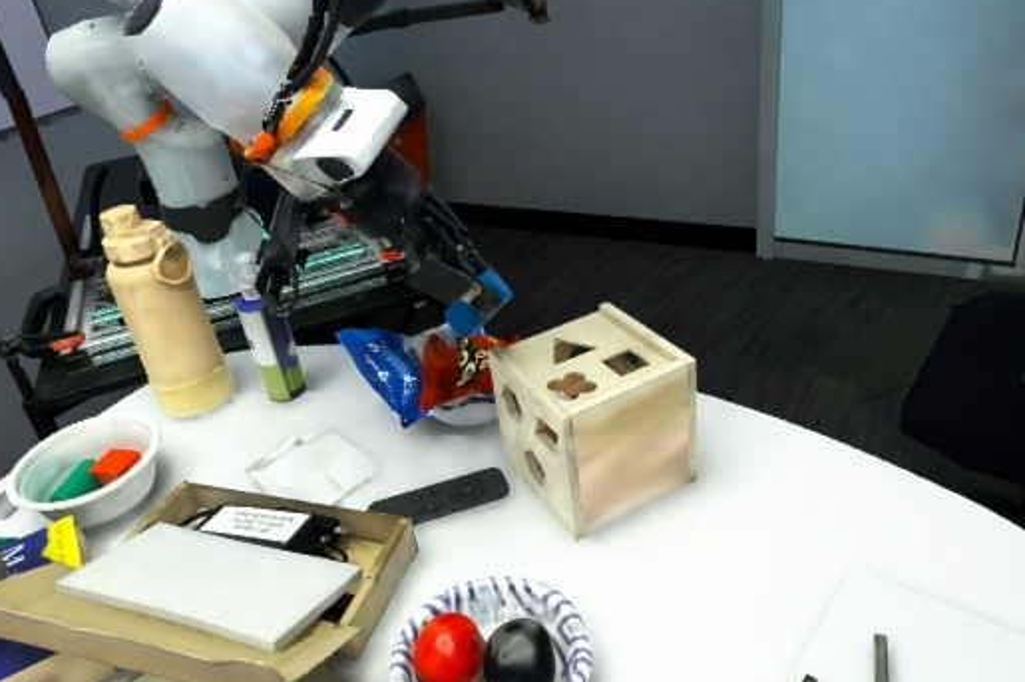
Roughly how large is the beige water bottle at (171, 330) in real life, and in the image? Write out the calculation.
Real span ~ 20.8 cm
Edge pixels: (142, 258), (205, 413)
Span in the image = sqrt((205 - 142)**2 + (413 - 258)**2) = 167 px
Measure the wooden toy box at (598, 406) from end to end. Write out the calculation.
Real span ~ 19.3 cm
Edge pixels: (566, 324), (639, 508)
Span in the image = sqrt((639 - 566)**2 + (508 - 324)**2) = 198 px
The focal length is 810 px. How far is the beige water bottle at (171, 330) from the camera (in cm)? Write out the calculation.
Depth = focal length * real span / span in the image = 810 * 20.8 / 167 = 100.9 cm
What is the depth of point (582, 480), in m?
0.71
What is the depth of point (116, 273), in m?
0.91
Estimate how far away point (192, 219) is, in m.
1.12
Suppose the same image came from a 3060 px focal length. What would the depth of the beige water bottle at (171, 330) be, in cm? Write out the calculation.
Depth = focal length * real span / span in the image = 3060 * 20.8 / 167 = 381.1 cm
